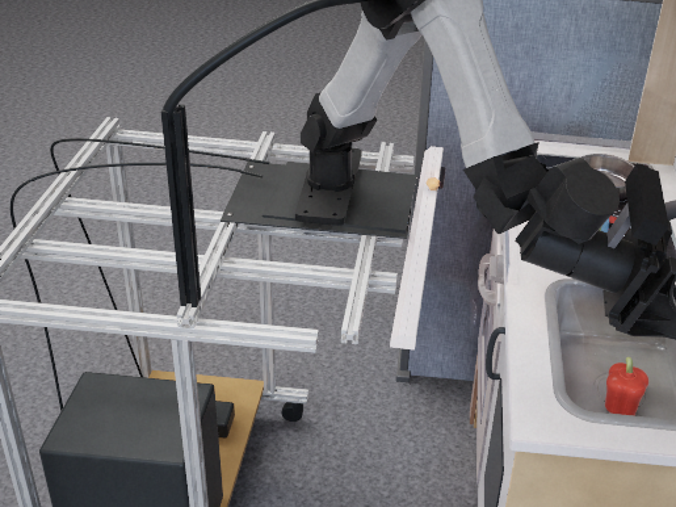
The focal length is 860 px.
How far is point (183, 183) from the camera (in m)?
0.930
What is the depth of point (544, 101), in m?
1.493
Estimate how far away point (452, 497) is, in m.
1.595
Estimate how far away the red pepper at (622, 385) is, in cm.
96.8
